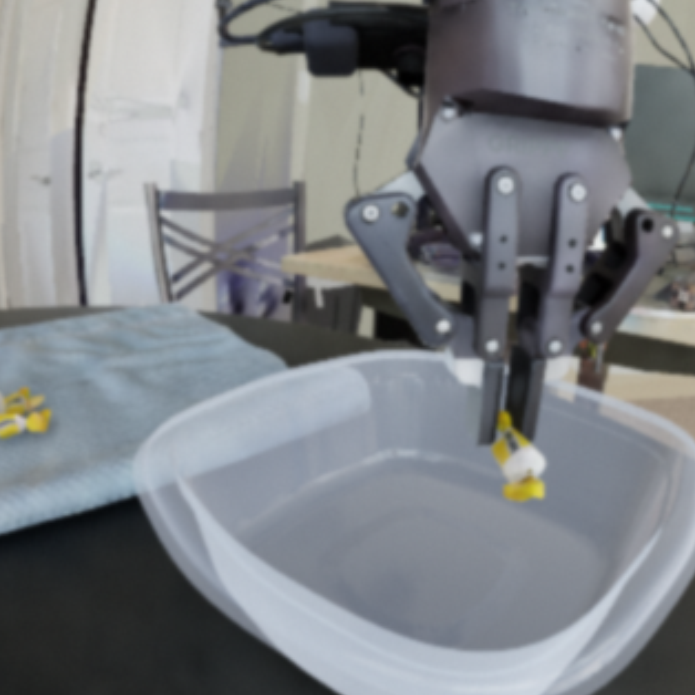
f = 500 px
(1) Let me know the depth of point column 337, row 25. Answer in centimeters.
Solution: 19.3 cm.
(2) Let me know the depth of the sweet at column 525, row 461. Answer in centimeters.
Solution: 16.9 cm.
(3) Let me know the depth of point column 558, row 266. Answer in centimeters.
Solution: 15.7 cm.
